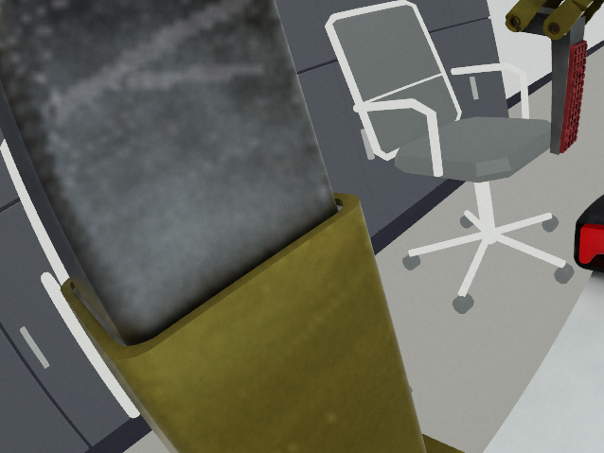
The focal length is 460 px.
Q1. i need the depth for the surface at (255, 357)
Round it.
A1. 7 inches

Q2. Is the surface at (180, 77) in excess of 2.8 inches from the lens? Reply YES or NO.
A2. YES

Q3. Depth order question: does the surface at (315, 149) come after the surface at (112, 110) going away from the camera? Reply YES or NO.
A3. YES

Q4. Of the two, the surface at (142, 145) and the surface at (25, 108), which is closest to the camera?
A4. The surface at (25, 108)

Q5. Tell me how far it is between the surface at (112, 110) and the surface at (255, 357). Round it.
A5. 5 inches

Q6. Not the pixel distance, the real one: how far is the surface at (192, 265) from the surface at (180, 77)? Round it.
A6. 3 inches

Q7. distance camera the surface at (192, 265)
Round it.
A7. 7 inches

